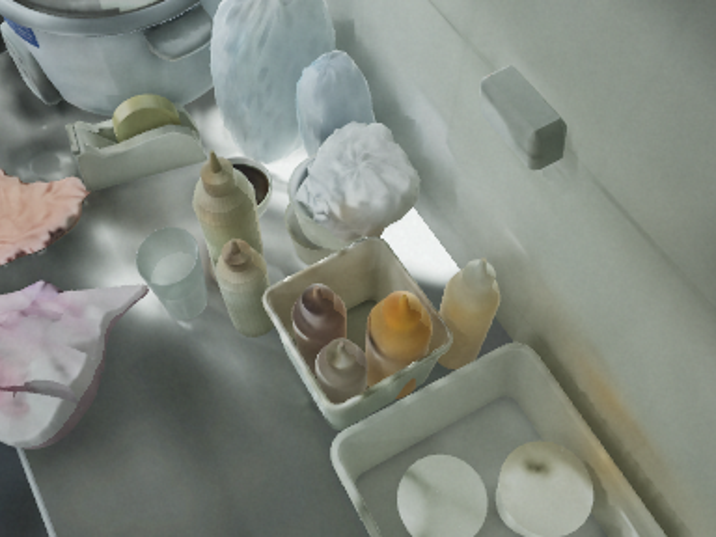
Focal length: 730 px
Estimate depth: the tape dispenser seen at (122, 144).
~1.071 meters

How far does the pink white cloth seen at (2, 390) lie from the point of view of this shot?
~0.904 meters

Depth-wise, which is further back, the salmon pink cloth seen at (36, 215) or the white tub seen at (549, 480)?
The salmon pink cloth

